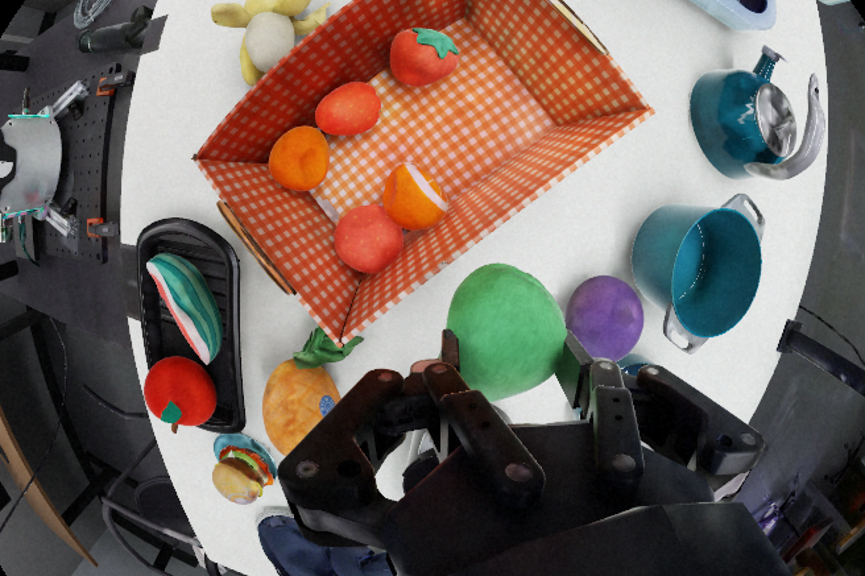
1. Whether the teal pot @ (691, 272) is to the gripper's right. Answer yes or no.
yes
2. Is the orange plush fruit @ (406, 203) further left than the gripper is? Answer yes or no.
yes
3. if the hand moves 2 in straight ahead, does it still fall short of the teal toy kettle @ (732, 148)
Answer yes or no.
yes
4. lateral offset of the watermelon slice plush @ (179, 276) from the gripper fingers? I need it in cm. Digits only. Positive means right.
-29.3
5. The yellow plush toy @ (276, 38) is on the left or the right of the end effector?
left
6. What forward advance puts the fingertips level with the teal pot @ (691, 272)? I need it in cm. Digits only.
15.3
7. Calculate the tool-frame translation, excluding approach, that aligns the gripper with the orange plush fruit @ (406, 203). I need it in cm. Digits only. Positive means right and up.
-5.8, 6.4
